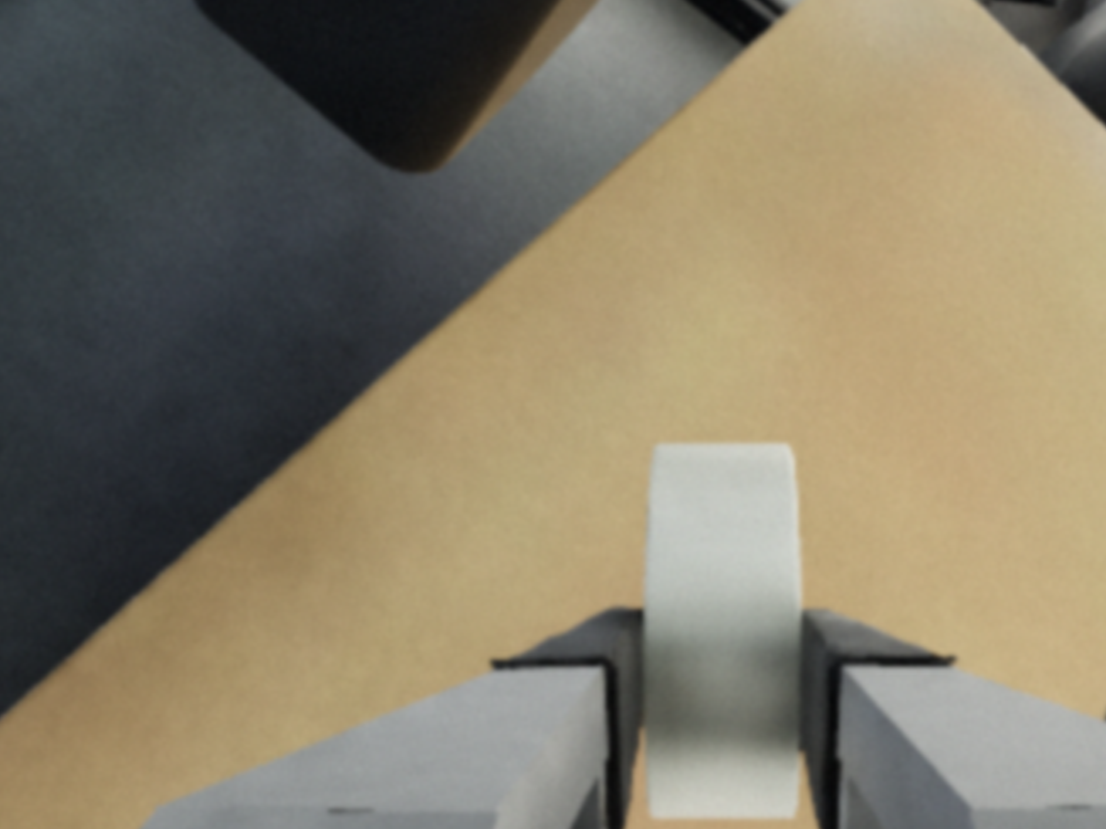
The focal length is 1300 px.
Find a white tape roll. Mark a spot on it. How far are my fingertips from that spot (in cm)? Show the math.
Where the fingertips would meet: pixel (719, 635), depth ≈ 16.6 cm
White tape roll: pixel (715, 661), depth ≈ 15.6 cm
Forward = object depth - fingertip depth = 15.6 - 16.6 = -1.0 cm
Right of the fingertips ≈ -0.1 cm
Down from the fingertips ≈ 0.0 cm
Straight-line distance = √(forward² + right² + down²) = √((-1.0)² + (-0.1)² + 0.0²) = 1.0 cm
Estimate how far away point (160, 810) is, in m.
0.089
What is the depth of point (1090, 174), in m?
0.445
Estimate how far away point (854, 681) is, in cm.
13.1
